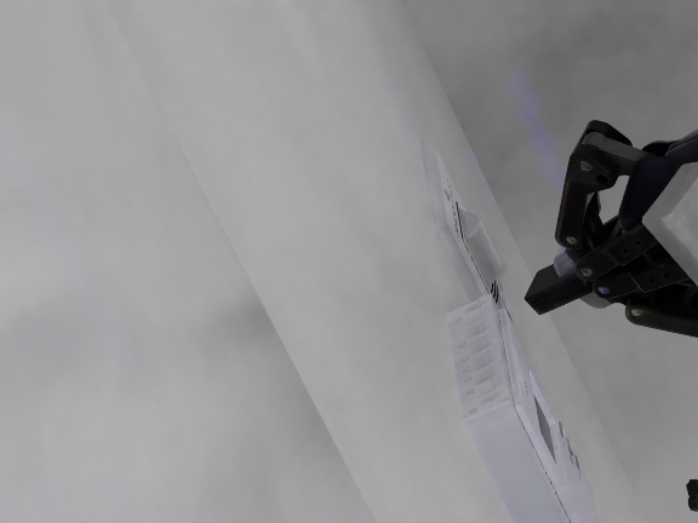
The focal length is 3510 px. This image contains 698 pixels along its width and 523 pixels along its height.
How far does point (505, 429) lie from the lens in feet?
4.80

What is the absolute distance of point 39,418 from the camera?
0.76 meters

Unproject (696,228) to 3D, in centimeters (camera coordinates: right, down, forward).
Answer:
(14.6, -1.4, 147.2)

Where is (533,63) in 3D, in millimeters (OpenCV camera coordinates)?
(95, -102, 1800)

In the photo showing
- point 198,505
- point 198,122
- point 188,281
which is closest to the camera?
point 198,505

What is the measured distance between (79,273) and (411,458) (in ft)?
1.59

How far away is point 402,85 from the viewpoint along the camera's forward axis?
5.463 feet

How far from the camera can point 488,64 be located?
179.9 centimetres

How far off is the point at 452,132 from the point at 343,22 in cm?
23.2

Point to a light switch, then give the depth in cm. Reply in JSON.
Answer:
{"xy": [458, 241], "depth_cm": 160.5}

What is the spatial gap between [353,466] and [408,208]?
35.7 cm

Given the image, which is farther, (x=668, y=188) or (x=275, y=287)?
(x=668, y=188)

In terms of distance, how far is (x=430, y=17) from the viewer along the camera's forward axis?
178.2 cm

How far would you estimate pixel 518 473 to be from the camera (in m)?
1.48

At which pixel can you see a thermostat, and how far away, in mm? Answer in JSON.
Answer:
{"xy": [516, 427], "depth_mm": 1464}

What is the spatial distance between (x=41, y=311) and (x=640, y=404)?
1154 millimetres

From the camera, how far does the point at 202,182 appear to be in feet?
3.70

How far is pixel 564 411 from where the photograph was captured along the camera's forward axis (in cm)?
179.2

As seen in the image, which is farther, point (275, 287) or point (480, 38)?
point (480, 38)
